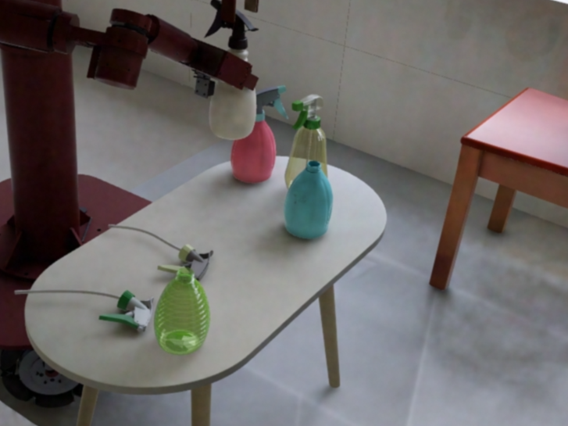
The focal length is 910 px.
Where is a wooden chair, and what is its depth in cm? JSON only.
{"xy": [548, 164], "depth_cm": 195.9}
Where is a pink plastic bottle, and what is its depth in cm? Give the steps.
Pixel: (248, 149)
Edge pixels: (231, 151), (275, 151)
Size in pixels = 275 - 231 = 44 px
Physical size ≈ 8.8 cm
Distance = focal length * physical size / size in pixels = 910 * 8.8 / 44 = 182.0 cm
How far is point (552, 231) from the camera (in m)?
2.52
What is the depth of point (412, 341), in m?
2.08
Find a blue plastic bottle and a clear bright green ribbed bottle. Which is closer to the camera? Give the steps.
Blue plastic bottle: at (316, 213), depth ≈ 164.0 cm
Clear bright green ribbed bottle: at (191, 311), depth ≈ 133.7 cm
Comparison: 133.7 < 164.0
Closer to the camera: clear bright green ribbed bottle
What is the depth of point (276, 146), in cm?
286.4
